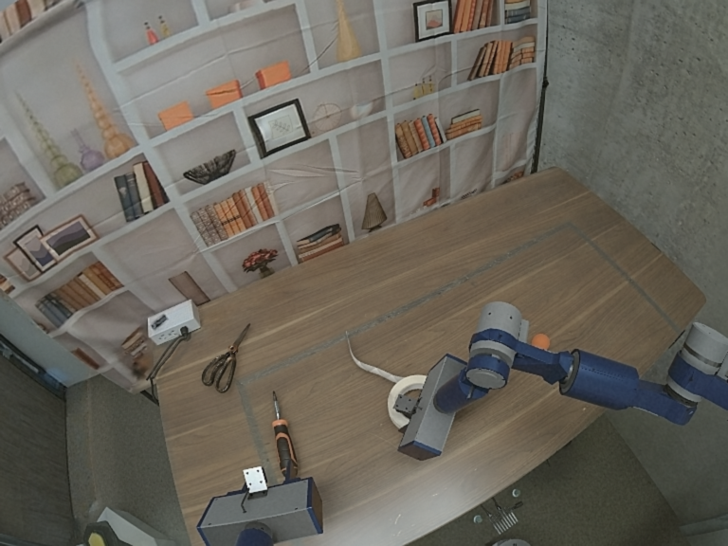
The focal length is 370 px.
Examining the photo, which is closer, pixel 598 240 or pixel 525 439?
pixel 525 439

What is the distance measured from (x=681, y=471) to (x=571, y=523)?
529mm

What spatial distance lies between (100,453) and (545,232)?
7.430ft

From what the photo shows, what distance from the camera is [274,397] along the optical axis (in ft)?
2.414

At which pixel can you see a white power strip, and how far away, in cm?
[172, 319], 85.3 cm

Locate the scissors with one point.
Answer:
(229,354)

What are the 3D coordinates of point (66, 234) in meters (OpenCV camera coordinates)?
(-0.604, -0.078, 0.577)

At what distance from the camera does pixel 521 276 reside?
907 mm

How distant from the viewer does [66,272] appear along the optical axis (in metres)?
0.623

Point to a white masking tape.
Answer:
[405,387]

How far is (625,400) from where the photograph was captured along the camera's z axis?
1.126ft

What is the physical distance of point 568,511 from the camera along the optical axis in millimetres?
1156

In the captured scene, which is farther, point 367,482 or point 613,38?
point 613,38

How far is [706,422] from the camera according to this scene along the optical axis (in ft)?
2.756

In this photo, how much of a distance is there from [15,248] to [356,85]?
0.801m

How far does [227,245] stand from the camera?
82.6 cm

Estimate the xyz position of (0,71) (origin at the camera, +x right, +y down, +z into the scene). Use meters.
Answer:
(-0.587, -0.325, 0.319)

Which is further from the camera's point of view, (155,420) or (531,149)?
(155,420)

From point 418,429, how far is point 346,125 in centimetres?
62.8

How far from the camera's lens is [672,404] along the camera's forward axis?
32.6 centimetres
